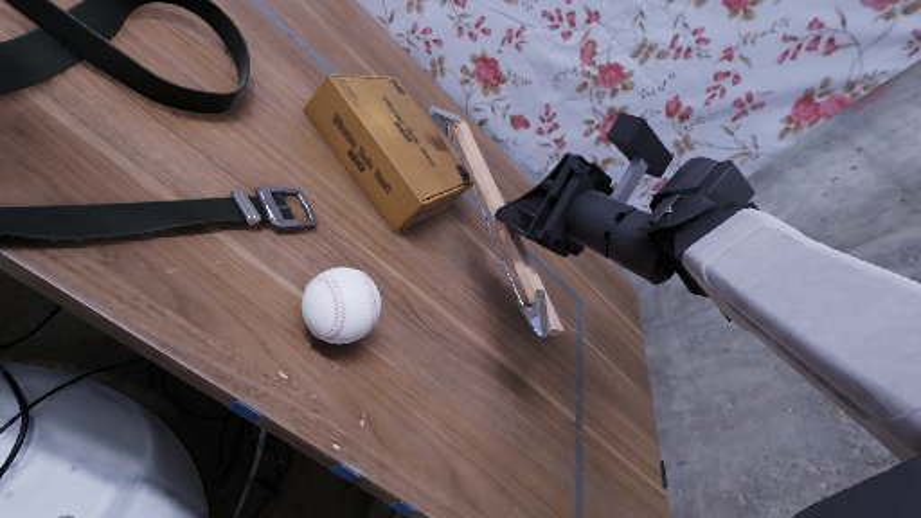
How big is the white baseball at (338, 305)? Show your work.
Actual size ≈ 6.8 cm
Edges: (302, 305), (380, 305)
Apparent size = 380 − 302 = 78 px
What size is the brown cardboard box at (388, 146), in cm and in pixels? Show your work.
Actual size ≈ 21.5 cm
Edges: (334, 73), (437, 212)
Apparent size = √((437 − 334)² + (212 − 73)²) = 173 px
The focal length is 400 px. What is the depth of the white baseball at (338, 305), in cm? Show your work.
Distance from the camera = focal length × actual size ÷ apparent size = 400 × 6.8 ÷ 78 = 34.9 cm
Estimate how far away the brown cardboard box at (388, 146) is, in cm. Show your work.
Distance from the camera = focal length × actual size ÷ apparent size = 400 × 21.5 ÷ 173 = 49.7 cm
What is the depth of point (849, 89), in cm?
73.4
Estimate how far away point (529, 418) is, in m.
0.526
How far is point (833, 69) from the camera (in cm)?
71.9
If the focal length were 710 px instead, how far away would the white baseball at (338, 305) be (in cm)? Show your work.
Distance from the camera = focal length × actual size ÷ apparent size = 710 × 6.8 ÷ 78 = 61.9 cm
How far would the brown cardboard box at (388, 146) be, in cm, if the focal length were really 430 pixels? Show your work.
Distance from the camera = focal length × actual size ÷ apparent size = 430 × 21.5 ÷ 173 = 53.4 cm
